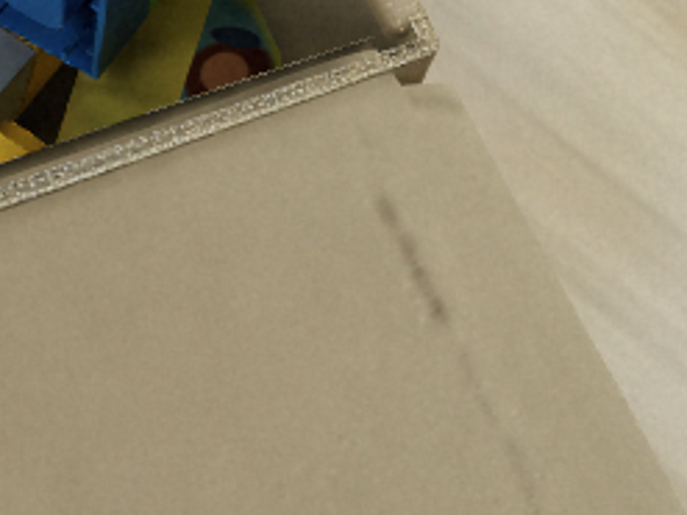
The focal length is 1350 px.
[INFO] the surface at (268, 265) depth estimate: 7.7 inches
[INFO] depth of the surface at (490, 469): 7.6 inches
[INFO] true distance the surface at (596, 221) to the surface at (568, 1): 2.4 inches
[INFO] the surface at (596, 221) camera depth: 12.8 inches
